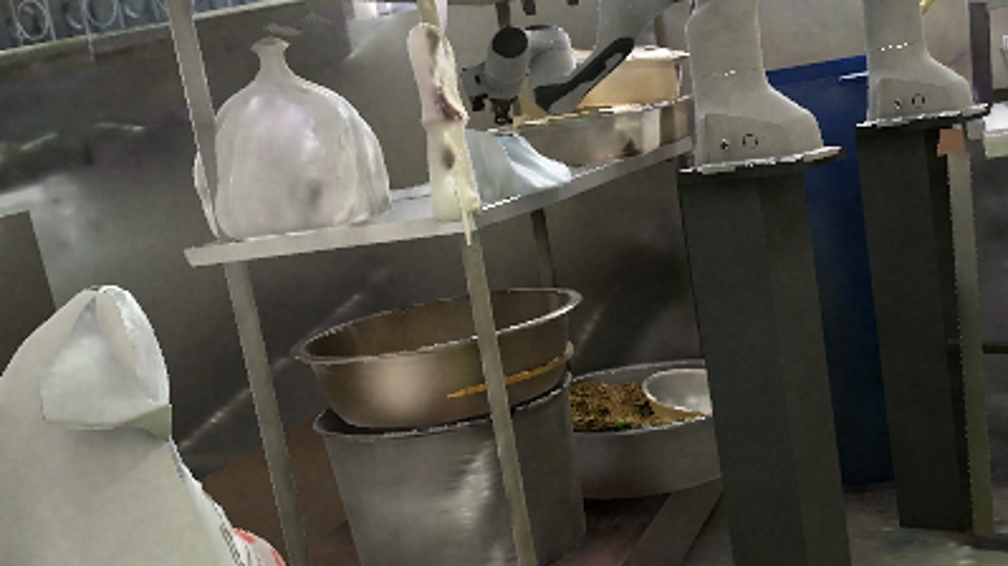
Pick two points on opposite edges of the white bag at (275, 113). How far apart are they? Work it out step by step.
Actual size ≈ 33.1 cm
Endpoints: (260, 41), (302, 232)
Size in the image = √((302 − 260)² + (232 − 41)²) = 196 px
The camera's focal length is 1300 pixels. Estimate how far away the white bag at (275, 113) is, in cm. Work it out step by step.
Distance from the camera = focal length × actual size / size in the image = 1300 × 33.1 / 196 = 219.5 cm
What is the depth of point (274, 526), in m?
2.805
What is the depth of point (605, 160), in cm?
280.1
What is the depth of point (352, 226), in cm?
211.9
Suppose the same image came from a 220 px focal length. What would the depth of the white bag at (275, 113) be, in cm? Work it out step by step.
Distance from the camera = focal length × actual size / size in the image = 220 × 33.1 / 196 = 37.2 cm
